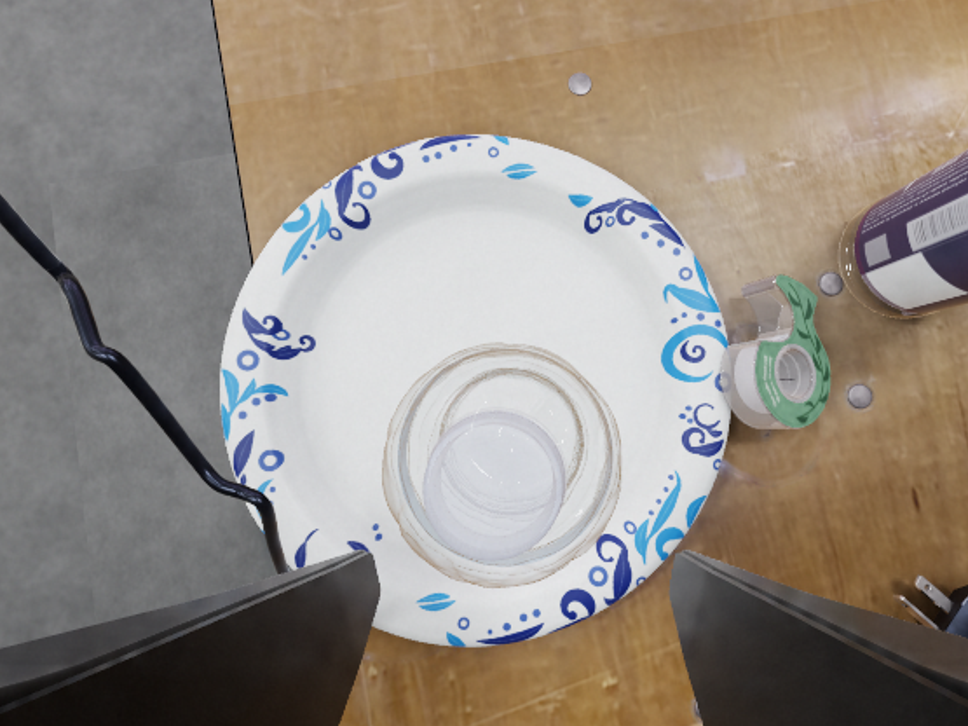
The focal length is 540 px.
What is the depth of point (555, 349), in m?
0.29
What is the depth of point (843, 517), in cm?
28.5
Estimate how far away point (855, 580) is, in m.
0.28
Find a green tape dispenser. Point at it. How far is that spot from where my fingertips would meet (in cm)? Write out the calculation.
Where the fingertips would meet: at (523, 573), depth ≈ 10.0 cm
Green tape dispenser: at (764, 386), depth ≈ 24.9 cm
Ahead = object depth - fingertip depth = 24.9 - 10.0 = 14.9 cm
Right of the fingertips ≈ 10.7 cm
Down from the fingertips ≈ -2.5 cm
Total distance = sqrt(ahead^2 + right^2 + down^2) = sqrt(14.9^2 + 10.7^2 + (-2.5)^2) = 18.5 cm
